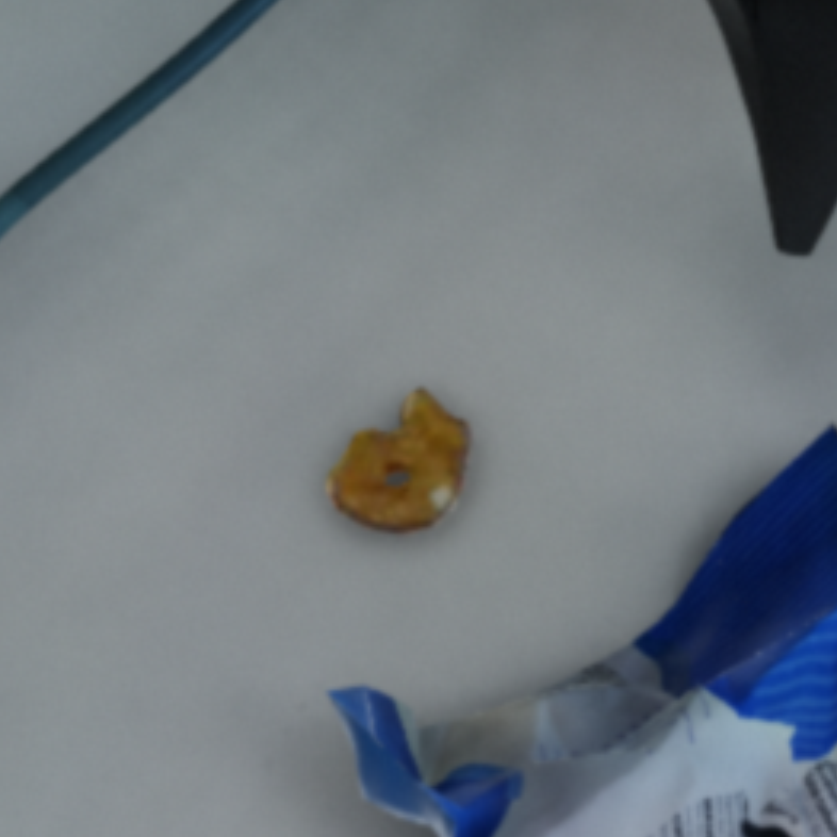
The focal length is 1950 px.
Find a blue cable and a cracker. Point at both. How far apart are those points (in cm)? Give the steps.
Blue cable: pixel (218, 36), depth ≈ 56.9 cm
Cracker: pixel (391, 509), depth ≈ 53.2 cm
Gap in the image plane ≈ 14.9 cm
Depth gap = 56.9 − 53.2 = 3.7 cm
Total distance = √(gap in the image plane² + depth gap²) = √(14.9² + 3.7²) = 15.4 cm
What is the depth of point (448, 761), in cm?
47.3
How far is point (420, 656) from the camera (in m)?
0.514
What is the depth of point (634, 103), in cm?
59.6
